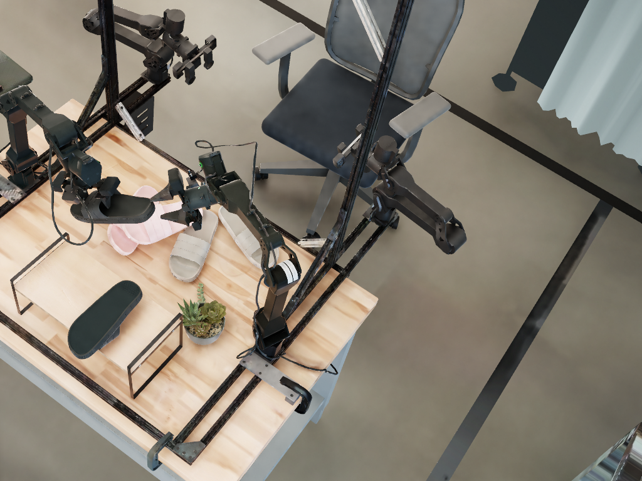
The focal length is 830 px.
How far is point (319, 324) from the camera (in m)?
2.403
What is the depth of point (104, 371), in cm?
222.0
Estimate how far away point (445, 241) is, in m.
2.421
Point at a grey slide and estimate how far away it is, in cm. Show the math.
Position in the image: (182, 253)
Edge pixels: (177, 238), (208, 250)
Size in the image = √((208 - 177)² + (250 - 238)²) = 33 px
Real size ≈ 9.8 cm
Distance from the camera = focal length × real size / size in the image = 830 × 9.8 / 33 = 246.5 cm
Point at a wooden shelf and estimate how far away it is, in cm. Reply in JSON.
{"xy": [79, 276], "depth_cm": 220.6}
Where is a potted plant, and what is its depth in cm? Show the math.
Position in the image: (197, 328)
Edge pixels: (199, 344), (201, 302)
Size in the image = √((201 - 199)² + (344 - 302)²) = 42 px
Real size ≈ 11.7 cm
Distance from the camera = focal length × real size / size in the image = 830 × 11.7 / 42 = 231.2 cm
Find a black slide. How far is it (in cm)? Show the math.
Position in the image: (105, 315)
Edge pixels: (70, 351), (140, 288)
Size in the image = √((140 - 70)² + (351 - 288)²) = 94 px
Real size ≈ 23.4 cm
Distance from the camera = focal length × real size / size in the image = 830 × 23.4 / 94 = 206.6 cm
